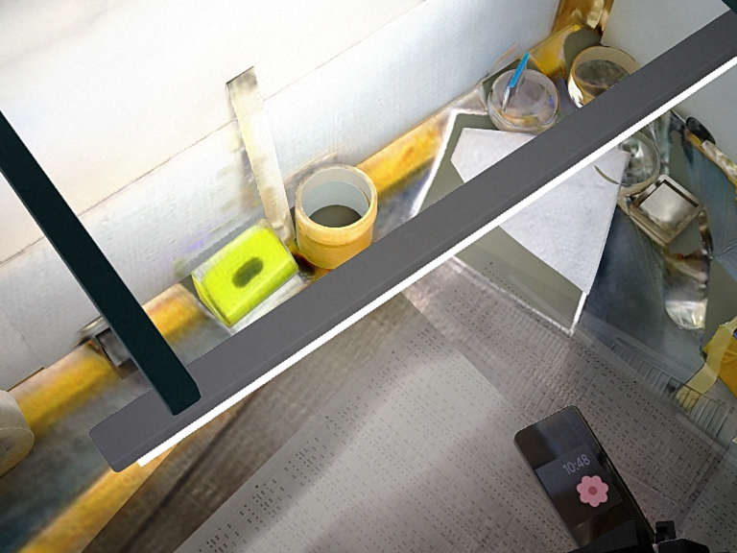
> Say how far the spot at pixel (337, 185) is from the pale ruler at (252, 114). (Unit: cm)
about 20.1 centimeters
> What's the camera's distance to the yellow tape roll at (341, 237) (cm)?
about 112.0 centimeters
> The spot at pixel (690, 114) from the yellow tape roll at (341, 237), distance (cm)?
about 45.0 centimeters
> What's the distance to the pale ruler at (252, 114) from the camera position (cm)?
about 99.5 centimeters
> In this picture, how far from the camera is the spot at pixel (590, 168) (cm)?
about 121.8 centimeters
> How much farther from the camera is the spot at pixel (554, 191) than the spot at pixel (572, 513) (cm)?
about 16.3 centimeters
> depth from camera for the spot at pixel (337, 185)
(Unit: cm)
about 117.6 centimeters
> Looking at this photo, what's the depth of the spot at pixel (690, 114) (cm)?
about 125.4 centimeters
